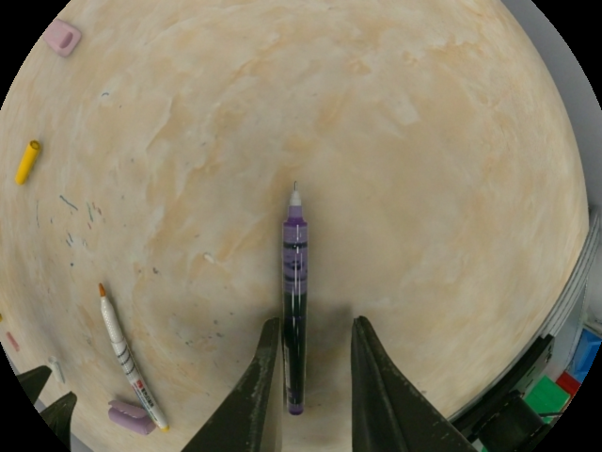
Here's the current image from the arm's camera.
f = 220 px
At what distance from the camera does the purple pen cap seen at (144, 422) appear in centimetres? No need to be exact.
9 centimetres.

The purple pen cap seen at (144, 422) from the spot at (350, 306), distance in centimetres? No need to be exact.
19 centimetres.

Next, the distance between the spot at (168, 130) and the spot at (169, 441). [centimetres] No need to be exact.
26 centimetres.

